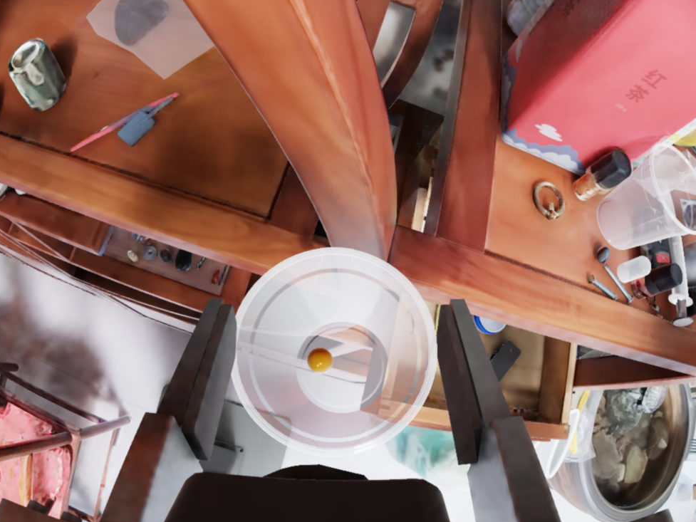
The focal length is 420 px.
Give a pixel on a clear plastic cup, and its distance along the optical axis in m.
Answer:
[362, 393], 0.172 m

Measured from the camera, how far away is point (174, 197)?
254 mm

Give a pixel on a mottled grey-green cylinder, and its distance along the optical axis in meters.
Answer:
[42, 80], 0.227 meters

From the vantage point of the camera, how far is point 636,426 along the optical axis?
1141 mm

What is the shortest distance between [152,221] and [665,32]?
307mm

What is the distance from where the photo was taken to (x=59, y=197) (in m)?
0.239

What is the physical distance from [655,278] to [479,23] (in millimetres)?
229

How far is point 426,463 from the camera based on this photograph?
3.453 ft

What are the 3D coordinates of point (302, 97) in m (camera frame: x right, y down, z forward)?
(-0.011, -0.040, 0.096)

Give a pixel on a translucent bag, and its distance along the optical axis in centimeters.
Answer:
(140, 16), 27.2 centimeters

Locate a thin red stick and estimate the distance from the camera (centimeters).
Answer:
(104, 132), 25.8 centimeters

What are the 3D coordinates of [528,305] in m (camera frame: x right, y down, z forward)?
(0.101, 0.025, 0.219)

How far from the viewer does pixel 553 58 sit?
0.654ft

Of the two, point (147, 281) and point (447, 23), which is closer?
point (447, 23)

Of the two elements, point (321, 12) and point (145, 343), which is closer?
point (321, 12)

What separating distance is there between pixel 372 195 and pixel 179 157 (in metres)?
0.188

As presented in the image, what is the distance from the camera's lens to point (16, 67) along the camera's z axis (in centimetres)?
21.5

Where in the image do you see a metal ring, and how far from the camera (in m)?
[535,196], 0.244 m

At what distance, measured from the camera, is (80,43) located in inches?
10.89

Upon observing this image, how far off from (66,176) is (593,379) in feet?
1.752

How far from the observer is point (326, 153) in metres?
0.118

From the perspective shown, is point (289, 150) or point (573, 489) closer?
point (289, 150)

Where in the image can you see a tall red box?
(609,74)
